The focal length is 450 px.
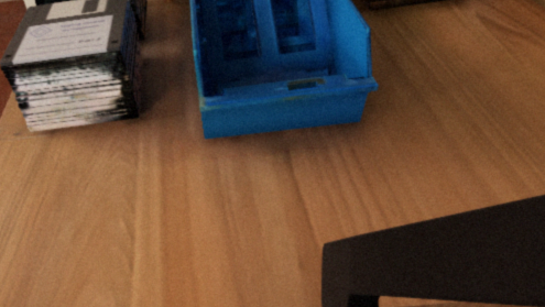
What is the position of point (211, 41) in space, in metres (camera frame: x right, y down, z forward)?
(-0.053, -0.093, 0.360)

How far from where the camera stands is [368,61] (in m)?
0.306

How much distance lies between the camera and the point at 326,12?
37.3 centimetres

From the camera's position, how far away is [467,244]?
0.057 meters

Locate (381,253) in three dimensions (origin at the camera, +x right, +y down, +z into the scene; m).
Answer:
(0.016, 0.015, 0.076)

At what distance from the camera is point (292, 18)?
0.434 meters

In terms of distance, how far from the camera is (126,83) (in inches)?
12.80

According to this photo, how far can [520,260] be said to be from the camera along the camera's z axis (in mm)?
50

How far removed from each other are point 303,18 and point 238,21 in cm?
6.5

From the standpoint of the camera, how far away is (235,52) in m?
0.399

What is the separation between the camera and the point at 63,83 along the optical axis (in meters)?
0.313

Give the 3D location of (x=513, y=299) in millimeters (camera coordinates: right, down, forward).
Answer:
(23, 14, 51)

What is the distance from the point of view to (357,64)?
0.324m
